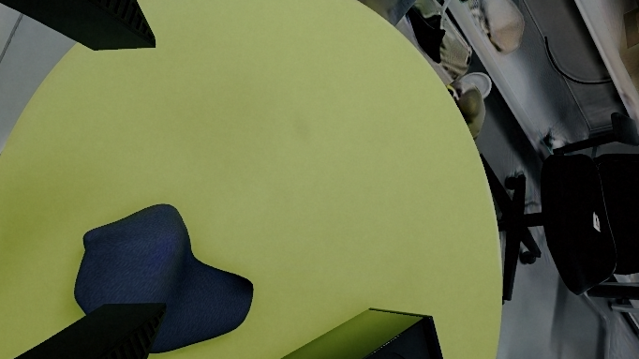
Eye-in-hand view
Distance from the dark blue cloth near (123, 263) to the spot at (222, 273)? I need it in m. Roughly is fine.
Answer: 0.09 meters.
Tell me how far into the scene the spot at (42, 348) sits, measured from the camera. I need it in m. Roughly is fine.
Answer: 0.14 meters.
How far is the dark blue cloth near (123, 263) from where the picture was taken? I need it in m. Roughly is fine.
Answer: 0.26 meters.
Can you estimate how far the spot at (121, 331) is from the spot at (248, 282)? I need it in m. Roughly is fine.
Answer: 0.20 meters.
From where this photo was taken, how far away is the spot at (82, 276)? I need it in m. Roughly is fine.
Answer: 0.25 meters.
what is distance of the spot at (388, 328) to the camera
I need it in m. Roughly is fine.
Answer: 0.38 meters.
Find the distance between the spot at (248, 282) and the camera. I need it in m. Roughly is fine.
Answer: 0.35 meters.
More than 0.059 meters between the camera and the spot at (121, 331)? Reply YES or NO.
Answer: YES.
